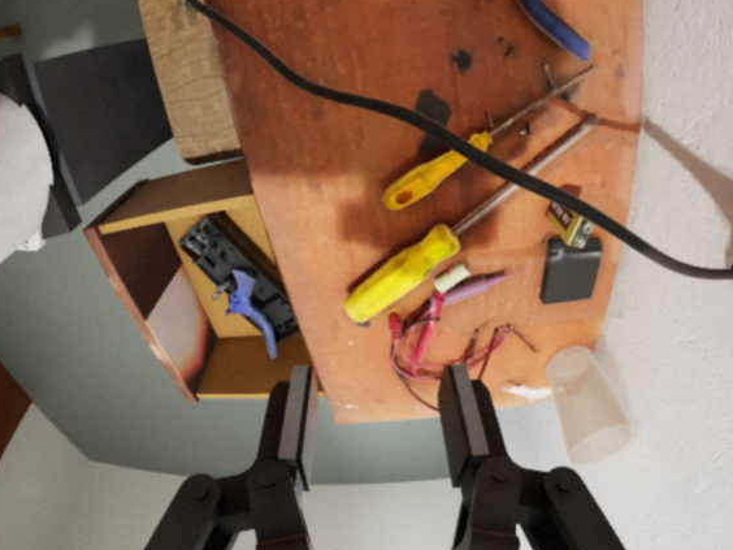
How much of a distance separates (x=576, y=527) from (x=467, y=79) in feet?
0.82

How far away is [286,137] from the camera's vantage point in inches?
10.23

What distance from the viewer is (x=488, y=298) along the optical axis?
340 mm

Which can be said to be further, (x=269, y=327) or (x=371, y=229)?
(x=269, y=327)

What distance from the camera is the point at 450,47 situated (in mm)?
221

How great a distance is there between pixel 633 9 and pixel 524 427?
0.71 metres

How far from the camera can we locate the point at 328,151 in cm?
26.6

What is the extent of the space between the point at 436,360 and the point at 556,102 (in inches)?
10.38

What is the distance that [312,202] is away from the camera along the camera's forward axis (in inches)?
11.39

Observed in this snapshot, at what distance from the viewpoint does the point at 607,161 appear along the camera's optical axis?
0.26m

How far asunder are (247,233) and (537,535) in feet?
1.42

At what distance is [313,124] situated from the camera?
254 mm

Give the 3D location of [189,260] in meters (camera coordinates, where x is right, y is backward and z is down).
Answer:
(-0.233, -0.483, -0.019)

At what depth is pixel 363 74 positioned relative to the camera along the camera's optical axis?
23.4cm

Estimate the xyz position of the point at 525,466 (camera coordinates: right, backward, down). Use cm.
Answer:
(31.6, -67.7, 37.7)

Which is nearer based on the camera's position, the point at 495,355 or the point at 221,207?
the point at 221,207

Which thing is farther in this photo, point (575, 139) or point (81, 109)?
point (81, 109)
